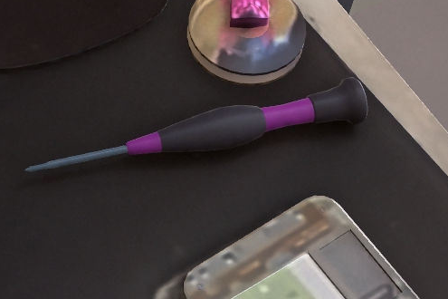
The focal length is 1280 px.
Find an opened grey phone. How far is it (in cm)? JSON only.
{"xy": [266, 245], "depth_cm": 44.1}
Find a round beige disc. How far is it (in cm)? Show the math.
Location: (238, 30)
Opposite edges: (187, 33), (305, 33)
Apparent span = 305 − 187 = 118 px
Real span ≈ 4.5 cm
Distance = focal length × real span ÷ apparent span = 1280 × 4.5 ÷ 118 = 48.8 cm
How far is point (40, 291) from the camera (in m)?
0.432
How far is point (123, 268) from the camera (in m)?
0.440
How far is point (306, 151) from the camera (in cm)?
47.5
